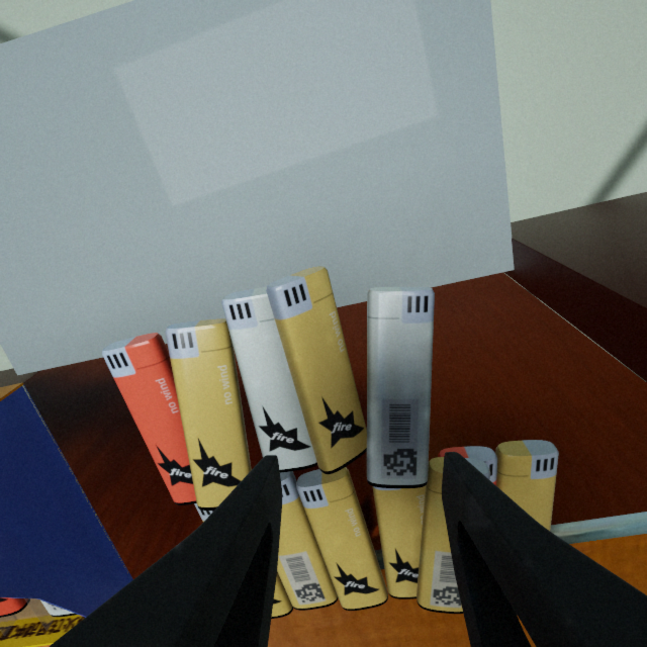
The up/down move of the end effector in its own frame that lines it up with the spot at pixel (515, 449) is 51 millimeters down.
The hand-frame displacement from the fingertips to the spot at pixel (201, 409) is 60 millimeters left, 29 millimeters down and 61 millimeters forward.
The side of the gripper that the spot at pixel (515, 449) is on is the right.
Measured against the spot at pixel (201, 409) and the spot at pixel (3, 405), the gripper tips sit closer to the spot at pixel (201, 409).
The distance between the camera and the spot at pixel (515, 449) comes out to 187 millimeters.
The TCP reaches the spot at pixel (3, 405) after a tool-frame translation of 144 millimeters left, 30 millimeters down and 63 millimeters forward.
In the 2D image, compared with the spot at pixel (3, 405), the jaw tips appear lower.
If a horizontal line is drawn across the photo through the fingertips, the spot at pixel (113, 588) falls below it.
